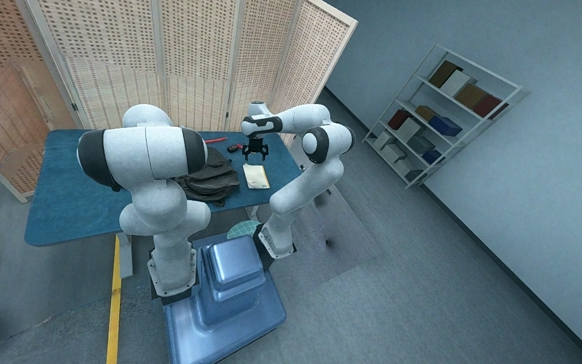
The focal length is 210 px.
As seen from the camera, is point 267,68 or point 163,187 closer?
point 163,187

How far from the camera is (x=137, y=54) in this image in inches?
45.71

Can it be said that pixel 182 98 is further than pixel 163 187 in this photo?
Yes

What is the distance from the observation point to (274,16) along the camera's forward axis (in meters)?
1.341

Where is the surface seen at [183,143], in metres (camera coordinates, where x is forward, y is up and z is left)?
(0.420, 0.079, 0.219)

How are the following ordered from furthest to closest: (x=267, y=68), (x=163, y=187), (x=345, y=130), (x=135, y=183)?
(x=267, y=68)
(x=345, y=130)
(x=163, y=187)
(x=135, y=183)

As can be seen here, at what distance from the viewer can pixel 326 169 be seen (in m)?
0.711

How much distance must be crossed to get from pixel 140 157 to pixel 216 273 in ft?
2.289

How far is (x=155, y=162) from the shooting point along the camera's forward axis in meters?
0.396

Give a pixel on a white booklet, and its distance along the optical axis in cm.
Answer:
[251, 174], 139.7 cm

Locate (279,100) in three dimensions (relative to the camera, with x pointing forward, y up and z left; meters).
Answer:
(1.794, 0.710, 0.101)

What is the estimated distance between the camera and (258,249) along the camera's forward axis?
1.203 meters

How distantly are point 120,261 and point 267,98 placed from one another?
1.681 m

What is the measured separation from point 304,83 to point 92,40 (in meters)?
1.183

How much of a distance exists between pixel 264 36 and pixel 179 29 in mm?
507

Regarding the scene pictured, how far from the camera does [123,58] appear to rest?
1129 mm

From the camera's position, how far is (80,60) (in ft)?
3.337

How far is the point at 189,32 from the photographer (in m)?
1.180
